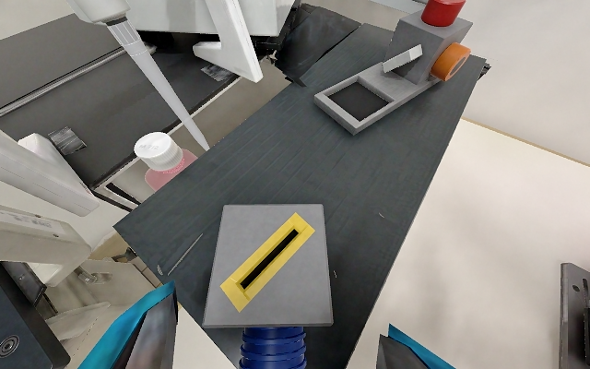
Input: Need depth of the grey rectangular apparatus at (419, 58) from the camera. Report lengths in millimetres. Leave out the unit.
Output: 264
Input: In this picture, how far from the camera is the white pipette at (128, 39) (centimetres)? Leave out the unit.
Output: 16.0
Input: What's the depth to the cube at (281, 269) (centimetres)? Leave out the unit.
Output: 11.1
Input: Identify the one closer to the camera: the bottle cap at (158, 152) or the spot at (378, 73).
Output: bottle cap at (158, 152)
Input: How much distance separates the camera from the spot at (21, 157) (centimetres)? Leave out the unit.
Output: 15.6
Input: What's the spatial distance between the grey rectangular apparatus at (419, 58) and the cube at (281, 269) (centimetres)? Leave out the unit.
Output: 33.2
